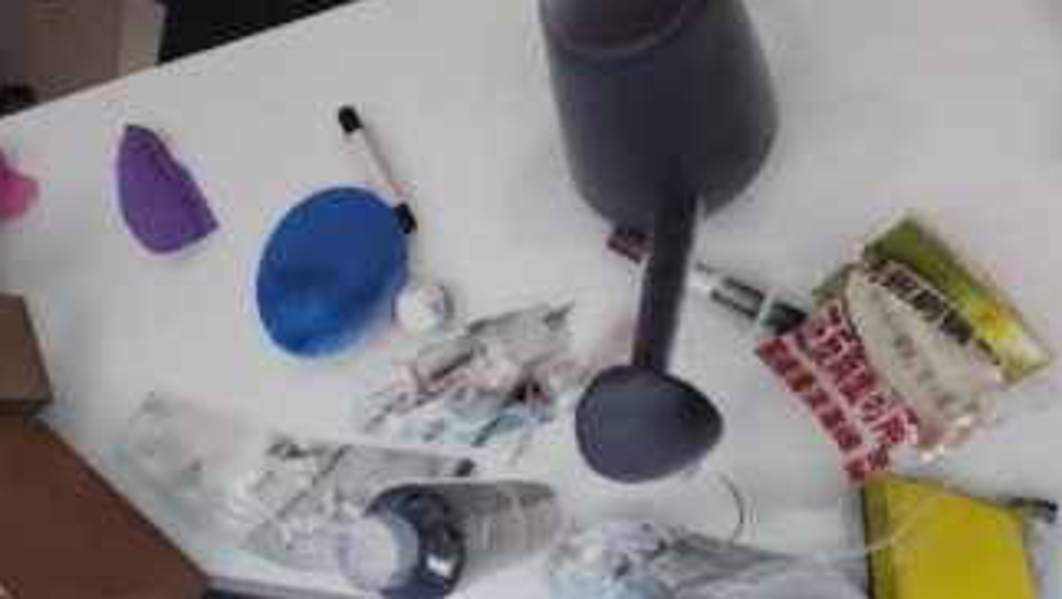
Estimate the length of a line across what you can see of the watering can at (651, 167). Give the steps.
Actual size ≈ 12.6 cm
Opposite edges: (568, 175), (765, 158)
Size in the image = √((765 - 568)² + (175 - 158)²) = 198 px
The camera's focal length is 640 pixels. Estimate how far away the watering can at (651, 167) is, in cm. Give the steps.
Depth = focal length × actual size / size in the image = 640 × 12.6 / 198 = 40.7 cm
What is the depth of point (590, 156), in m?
0.397
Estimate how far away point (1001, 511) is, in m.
0.350
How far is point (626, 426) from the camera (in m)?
0.223
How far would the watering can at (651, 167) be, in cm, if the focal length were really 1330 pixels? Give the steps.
Depth = focal length × actual size / size in the image = 1330 × 12.6 / 198 = 84.6 cm
